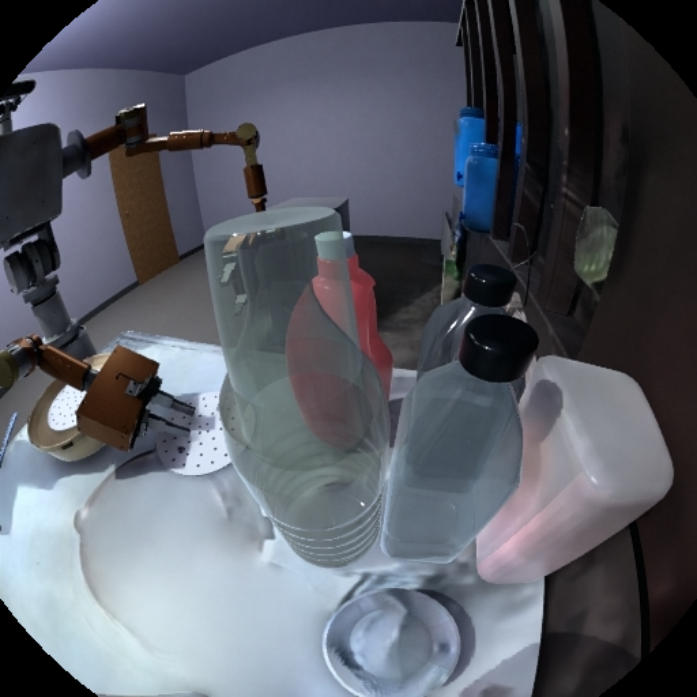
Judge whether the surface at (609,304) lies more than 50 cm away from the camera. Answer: No
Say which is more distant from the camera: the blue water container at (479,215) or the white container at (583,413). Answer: blue water container
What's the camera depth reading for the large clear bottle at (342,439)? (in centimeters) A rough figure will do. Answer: 13
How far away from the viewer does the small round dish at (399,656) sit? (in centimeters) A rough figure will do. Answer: 16
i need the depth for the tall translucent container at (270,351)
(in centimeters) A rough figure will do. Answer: 11
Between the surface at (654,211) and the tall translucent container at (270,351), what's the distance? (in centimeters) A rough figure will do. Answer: 32
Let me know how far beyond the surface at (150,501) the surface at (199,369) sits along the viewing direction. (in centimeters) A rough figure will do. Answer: 23
